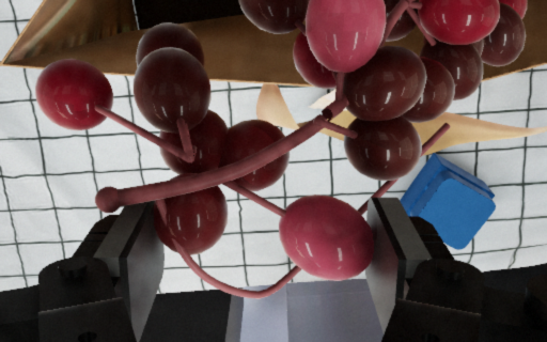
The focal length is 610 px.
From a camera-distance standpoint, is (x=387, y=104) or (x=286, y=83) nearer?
(x=387, y=104)

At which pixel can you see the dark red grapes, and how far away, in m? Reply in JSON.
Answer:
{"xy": [316, 232], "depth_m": 0.138}

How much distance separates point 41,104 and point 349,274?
8.8 centimetres

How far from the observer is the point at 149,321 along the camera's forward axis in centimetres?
81.5

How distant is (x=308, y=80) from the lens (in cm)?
17.0

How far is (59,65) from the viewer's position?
0.506 feet

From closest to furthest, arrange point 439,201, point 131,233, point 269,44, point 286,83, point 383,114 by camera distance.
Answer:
point 131,233 < point 383,114 < point 286,83 < point 269,44 < point 439,201

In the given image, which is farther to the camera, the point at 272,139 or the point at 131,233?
the point at 272,139

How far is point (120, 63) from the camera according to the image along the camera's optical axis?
0.31 metres

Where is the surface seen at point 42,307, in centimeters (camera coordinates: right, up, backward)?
(-3.7, -2.2, -9.9)

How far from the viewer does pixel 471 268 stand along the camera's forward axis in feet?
0.37

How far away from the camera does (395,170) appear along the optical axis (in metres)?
0.15

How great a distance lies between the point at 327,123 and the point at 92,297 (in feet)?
0.23

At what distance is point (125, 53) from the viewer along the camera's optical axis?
348 mm

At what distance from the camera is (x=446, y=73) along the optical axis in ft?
0.54

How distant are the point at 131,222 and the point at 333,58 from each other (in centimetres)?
6.0

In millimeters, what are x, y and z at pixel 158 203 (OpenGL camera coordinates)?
(-26, -7, -138)
